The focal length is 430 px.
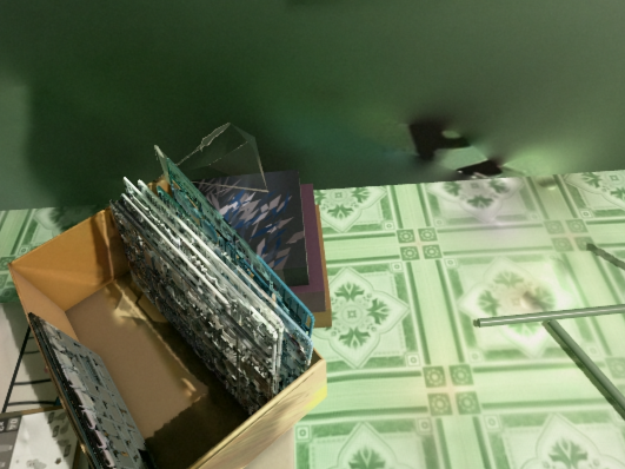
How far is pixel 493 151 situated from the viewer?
92.9 cm

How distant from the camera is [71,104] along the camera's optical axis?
2.564ft

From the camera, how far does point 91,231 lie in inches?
19.23

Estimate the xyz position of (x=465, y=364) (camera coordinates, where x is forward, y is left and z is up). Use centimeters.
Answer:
(76.5, -26.6, -22.7)

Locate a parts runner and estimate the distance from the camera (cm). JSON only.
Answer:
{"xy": [117, 418], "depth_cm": 41.6}

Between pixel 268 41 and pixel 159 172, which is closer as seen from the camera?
pixel 268 41

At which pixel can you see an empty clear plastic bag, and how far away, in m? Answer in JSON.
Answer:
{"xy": [238, 158], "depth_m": 0.748}

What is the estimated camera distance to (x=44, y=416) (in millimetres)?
469

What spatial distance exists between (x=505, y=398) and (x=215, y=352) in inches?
20.98

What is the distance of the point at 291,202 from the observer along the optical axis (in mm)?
711

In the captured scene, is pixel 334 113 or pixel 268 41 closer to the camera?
pixel 268 41

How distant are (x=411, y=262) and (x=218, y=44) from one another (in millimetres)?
542

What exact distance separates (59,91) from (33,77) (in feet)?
0.141

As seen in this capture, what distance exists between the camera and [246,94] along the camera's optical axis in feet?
2.569

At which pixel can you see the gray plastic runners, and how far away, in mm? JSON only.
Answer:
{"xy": [231, 342], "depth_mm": 381}

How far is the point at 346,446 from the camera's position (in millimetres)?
700

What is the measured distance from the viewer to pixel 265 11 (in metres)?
0.660

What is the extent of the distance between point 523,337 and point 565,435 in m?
0.162

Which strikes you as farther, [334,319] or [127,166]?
[127,166]

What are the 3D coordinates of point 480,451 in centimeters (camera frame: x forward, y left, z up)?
(68.7, -26.3, -34.0)
